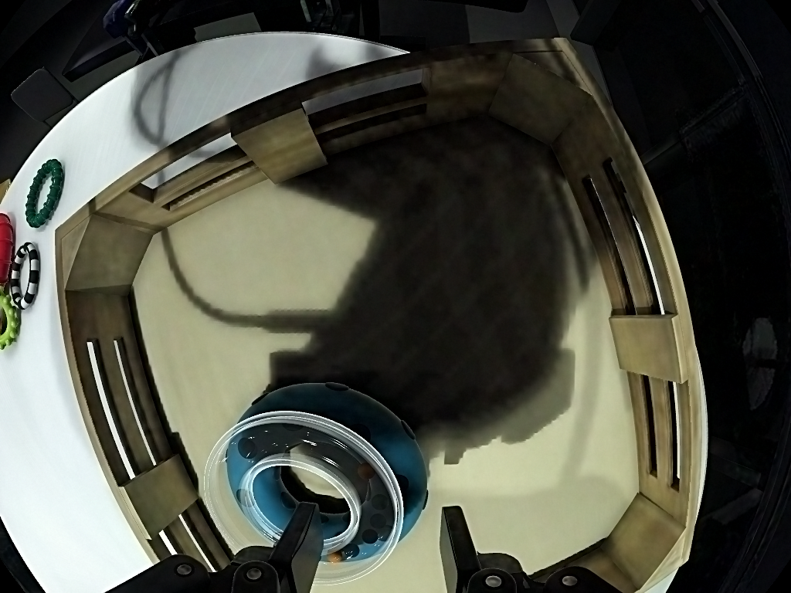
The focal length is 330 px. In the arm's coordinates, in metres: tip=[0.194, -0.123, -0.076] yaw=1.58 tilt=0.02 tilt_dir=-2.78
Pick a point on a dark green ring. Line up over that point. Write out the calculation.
Dark green ring: at (58, 177)
Spot straight below the gripper: (381, 508)
Error right in the image ~ -0.278 m
Error up in the image ~ 0.184 m
Image right, in the arm's axes = (cos(yaw), sin(yaw)) = (cos(1.58), sin(1.58)) = (-0.009, 1.000)
Image up, in the arm's axes = (-sin(yaw), cos(yaw)) = (-1.000, -0.009)
Move = error right * image right + error up * image up = -0.278 * (-0.009, 1.000) + 0.184 * (-1.000, -0.009) = (-0.181, -0.280) m
Target = tip + move = (0.194, -0.123) + (-0.181, -0.280) = (0.013, -0.403) m
Length of the move = sqrt((-0.181)**2 + (-0.280)**2) = 0.333 m
Lined up to begin with (within 0.02 m)? 0.333 >= 0.02, so no
